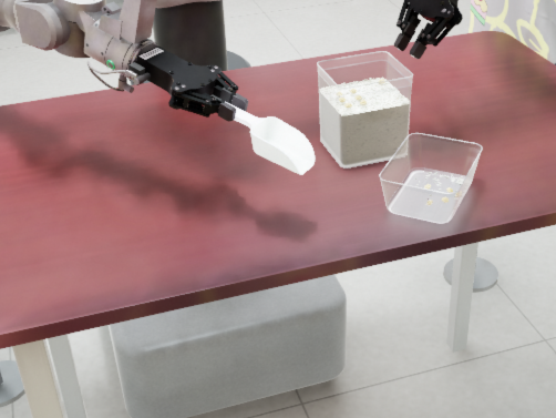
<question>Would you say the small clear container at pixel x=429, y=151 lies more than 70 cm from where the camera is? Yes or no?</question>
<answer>yes</answer>
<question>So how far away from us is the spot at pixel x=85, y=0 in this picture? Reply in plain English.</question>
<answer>In camera coordinates, the spot at pixel x=85, y=0 has a depth of 107.1 cm.</answer>
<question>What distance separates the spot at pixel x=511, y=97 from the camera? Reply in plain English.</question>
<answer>The camera sees the spot at pixel x=511, y=97 at a depth of 135.2 cm.</answer>
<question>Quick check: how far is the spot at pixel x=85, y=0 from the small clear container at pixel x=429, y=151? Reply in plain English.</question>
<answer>Going straight from the spot at pixel x=85, y=0 to the small clear container at pixel x=429, y=151 covers 49.7 cm.</answer>
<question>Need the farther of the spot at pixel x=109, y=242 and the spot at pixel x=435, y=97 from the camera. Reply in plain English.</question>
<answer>Of the pair the spot at pixel x=109, y=242 and the spot at pixel x=435, y=97, the one farther out is the spot at pixel x=435, y=97.</answer>
